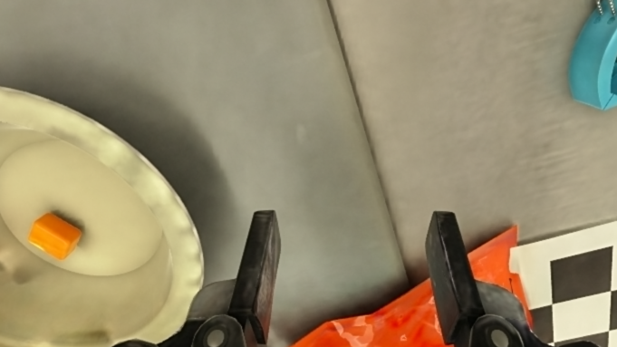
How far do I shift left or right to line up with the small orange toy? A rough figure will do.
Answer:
0.16 meters left
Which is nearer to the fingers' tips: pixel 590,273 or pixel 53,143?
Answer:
Pixel 53,143
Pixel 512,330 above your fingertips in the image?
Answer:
No
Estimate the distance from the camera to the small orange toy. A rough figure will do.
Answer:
~0.19 meters
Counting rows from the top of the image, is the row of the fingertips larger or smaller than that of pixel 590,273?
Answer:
Smaller
